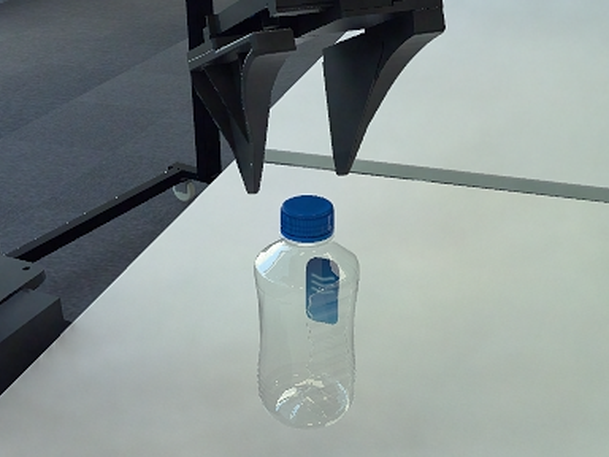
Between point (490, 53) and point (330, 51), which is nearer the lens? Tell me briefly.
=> Point (330, 51).
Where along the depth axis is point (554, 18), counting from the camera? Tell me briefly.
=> 1576 mm or so.
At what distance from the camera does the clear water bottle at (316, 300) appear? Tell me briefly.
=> Somewhere near 457 mm.
